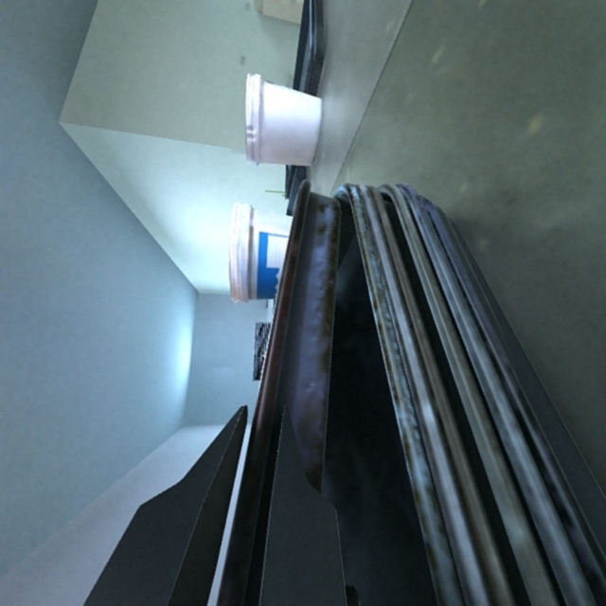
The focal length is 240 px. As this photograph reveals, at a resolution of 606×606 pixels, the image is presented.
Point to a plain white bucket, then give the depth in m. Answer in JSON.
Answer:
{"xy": [269, 134], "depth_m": 0.605}

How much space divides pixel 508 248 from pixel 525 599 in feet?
0.462

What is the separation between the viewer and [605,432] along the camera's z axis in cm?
9.2

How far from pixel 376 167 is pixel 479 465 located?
0.312 m

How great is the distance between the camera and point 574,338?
0.103m

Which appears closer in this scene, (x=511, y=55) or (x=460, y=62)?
(x=511, y=55)

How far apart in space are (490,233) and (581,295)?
5.7 centimetres

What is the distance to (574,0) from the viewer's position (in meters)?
0.108

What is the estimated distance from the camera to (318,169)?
628 mm

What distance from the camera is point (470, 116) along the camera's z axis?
0.528 feet

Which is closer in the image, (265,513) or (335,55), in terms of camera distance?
(265,513)

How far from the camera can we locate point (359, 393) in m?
0.181

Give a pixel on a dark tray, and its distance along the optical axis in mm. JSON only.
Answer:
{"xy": [528, 471], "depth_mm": 78}

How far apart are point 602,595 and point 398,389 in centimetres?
7.3

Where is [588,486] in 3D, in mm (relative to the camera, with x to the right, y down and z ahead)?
(107, 69, 89)

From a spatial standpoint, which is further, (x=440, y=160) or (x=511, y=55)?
(x=440, y=160)

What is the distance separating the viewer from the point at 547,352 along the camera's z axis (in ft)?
0.367

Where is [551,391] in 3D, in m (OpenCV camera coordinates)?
(0.115, 0.041, 0.110)

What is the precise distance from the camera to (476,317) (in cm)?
11.2
